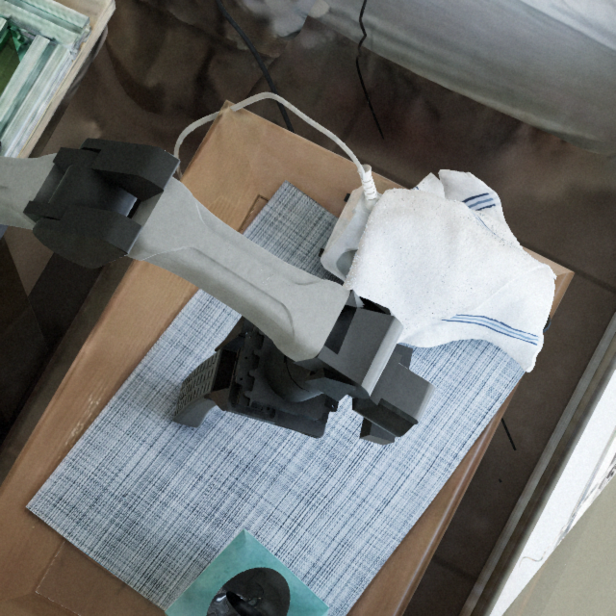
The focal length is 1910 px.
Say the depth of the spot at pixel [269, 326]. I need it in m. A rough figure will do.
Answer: 1.6 m
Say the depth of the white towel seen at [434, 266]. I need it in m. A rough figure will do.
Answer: 1.9 m
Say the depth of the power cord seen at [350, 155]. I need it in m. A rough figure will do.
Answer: 1.9 m
